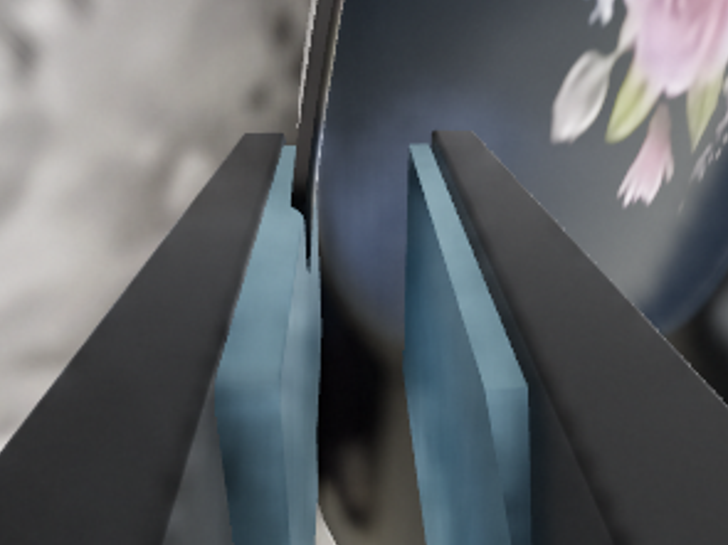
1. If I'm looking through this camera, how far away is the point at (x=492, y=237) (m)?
Roughly 0.041 metres from the viewpoint.
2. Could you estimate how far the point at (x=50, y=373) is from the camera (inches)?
2.7 inches or so.
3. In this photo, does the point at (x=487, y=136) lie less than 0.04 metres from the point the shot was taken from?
no
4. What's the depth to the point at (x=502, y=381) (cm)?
Roughly 3.0 centimetres from the viewpoint.
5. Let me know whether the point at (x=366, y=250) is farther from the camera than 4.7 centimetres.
yes
